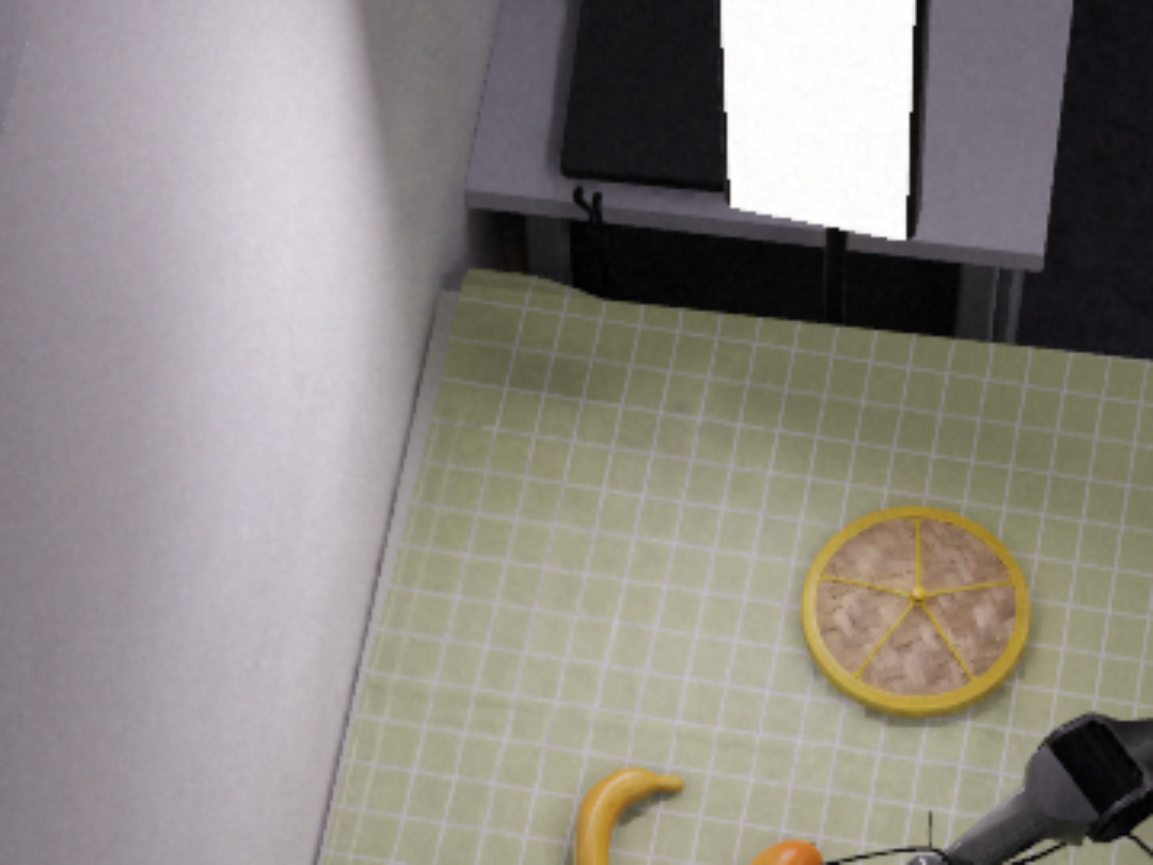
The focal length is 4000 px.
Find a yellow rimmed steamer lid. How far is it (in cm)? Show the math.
Pixel: (943, 555)
Edge pixels: (800, 611), (1030, 611)
Apparent size = 1030 − 800 = 230 px
True size ≈ 22.0 cm
Distance from the camera = focal length × true size ÷ apparent size = 4000 × 22.0 ÷ 230 = 382.6 cm
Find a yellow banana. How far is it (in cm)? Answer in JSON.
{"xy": [619, 796], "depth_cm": 372.1}
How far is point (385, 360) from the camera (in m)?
3.767
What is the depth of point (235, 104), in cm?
294.3
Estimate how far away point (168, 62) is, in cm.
270.9
